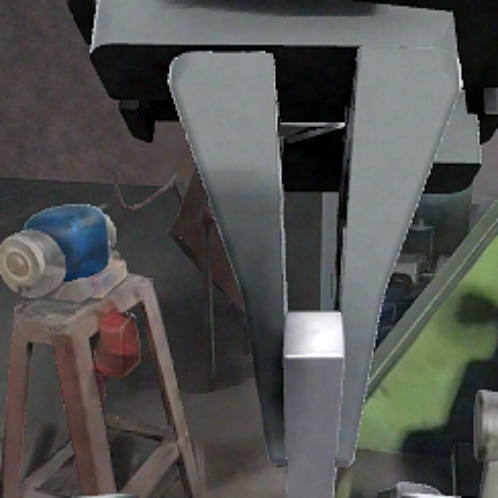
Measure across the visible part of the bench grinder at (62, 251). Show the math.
Real size ≈ 19.2 cm
Endpoints: (62, 206), (62, 299)
Size in the image = 299 - 206 = 93 px
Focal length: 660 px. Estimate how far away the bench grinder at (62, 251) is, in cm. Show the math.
Depth = focal length * real size / size in the image = 660 * 19.2 / 93 = 136.3 cm
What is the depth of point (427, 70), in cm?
12.2
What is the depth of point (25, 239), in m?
1.239
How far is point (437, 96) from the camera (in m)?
0.122
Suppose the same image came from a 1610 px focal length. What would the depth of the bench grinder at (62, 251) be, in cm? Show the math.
Depth = focal length * real size / size in the image = 1610 * 19.2 / 93 = 332.4 cm
